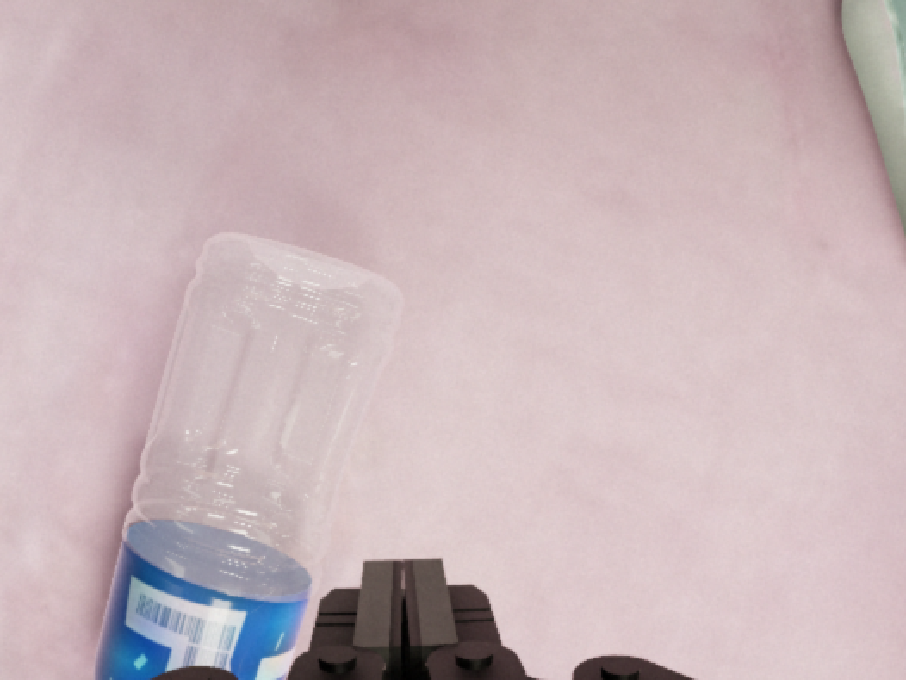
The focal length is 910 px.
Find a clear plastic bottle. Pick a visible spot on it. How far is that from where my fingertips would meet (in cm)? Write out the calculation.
Where the fingertips would meet: pixel (404, 627), depth ~ 15.4 cm
Clear plastic bottle: pixel (295, 314), depth ~ 24.3 cm
Ahead = object depth - fingertip depth = 24.3 - 15.4 = 8.9 cm
Right of the fingertips ~ -2.9 cm
Down from the fingertips ~ -6.9 cm
Straight-line distance = sqrt(ahead**2 + right**2 + down**2) = sqrt(8.9**2 + (-2.9)**2 + (-6.9)**2) = 11.6 cm
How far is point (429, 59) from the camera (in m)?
0.29
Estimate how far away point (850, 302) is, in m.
0.31
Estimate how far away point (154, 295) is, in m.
0.30
